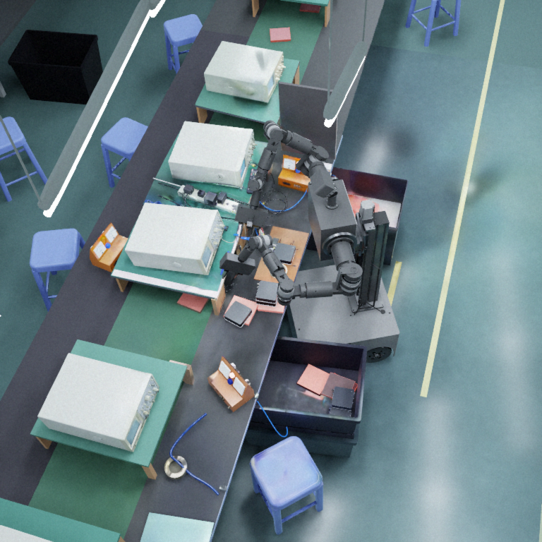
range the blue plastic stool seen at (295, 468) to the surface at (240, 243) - 4.0ft
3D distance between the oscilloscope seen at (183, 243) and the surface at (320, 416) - 3.6ft
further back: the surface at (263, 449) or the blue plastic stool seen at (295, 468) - The surface at (263, 449)
